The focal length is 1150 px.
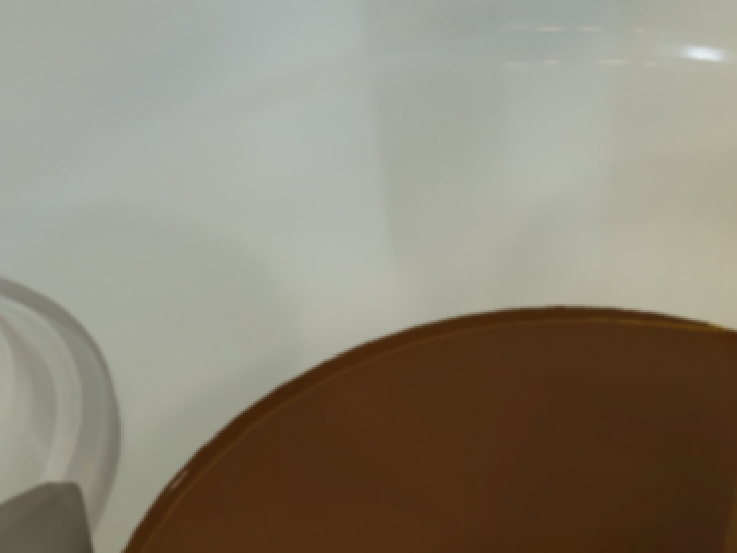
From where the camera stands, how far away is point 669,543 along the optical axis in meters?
0.086

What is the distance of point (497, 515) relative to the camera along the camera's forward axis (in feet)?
0.295

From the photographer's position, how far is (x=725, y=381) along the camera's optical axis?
0.100 m

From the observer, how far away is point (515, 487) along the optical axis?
0.302ft

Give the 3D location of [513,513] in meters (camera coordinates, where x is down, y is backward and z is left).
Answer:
(0.019, -0.090, -0.011)

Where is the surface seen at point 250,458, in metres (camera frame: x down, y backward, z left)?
(0.015, -0.097, 0.010)

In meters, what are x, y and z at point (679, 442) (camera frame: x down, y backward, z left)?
(0.014, -0.094, -0.026)

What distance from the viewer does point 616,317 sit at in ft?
0.350

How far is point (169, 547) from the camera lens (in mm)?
90

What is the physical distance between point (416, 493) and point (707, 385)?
0.028 metres

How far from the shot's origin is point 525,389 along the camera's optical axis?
0.331 ft

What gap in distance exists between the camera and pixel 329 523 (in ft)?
0.298

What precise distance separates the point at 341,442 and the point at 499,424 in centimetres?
1.3

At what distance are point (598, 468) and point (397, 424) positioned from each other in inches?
0.69

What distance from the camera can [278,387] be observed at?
102mm
